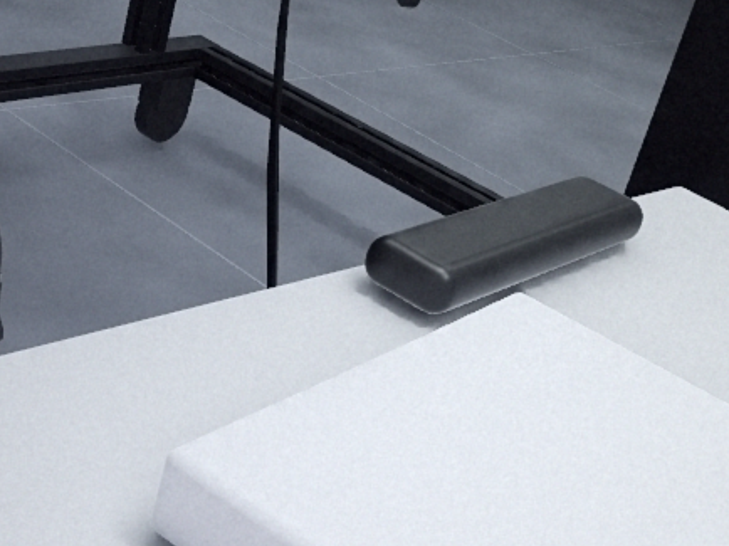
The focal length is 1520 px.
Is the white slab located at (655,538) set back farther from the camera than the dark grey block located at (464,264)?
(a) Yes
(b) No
(b)
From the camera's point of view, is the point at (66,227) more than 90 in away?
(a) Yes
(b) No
(b)
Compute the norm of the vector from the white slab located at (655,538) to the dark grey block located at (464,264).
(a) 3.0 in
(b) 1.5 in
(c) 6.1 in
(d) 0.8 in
(a)
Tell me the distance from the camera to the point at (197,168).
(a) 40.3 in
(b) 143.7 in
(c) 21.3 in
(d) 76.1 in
(d)
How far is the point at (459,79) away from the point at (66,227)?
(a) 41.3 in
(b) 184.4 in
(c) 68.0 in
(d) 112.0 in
(a)
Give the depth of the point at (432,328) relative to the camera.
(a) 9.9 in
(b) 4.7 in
(a)
